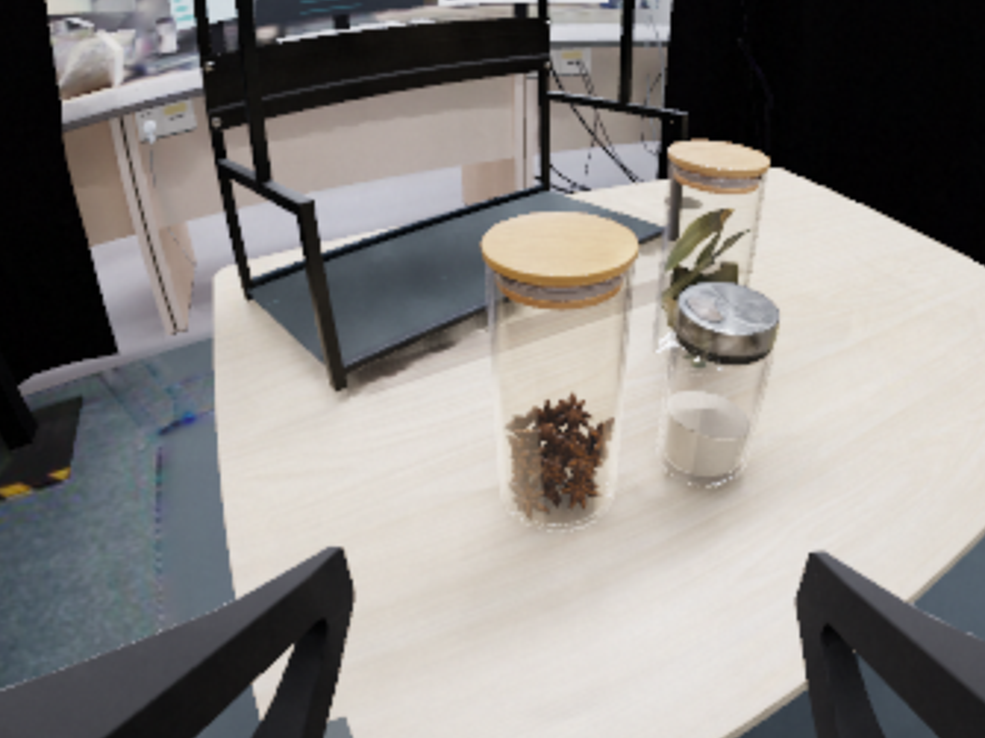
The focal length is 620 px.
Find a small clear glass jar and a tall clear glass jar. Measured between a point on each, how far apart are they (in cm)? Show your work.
Small clear glass jar: pixel (695, 377), depth ≈ 31.5 cm
Tall clear glass jar: pixel (539, 351), depth ≈ 25.9 cm
Offset across the image ≈ 7.9 cm
Depth offset = 31.5 − 25.9 = 5.6 cm
Distance = √(offset across the image² + depth offset²) = √(7.9² + 5.6²) = 9.7 cm
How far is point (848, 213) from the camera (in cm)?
75.2
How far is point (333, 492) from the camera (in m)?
0.340
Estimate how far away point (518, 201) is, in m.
0.726
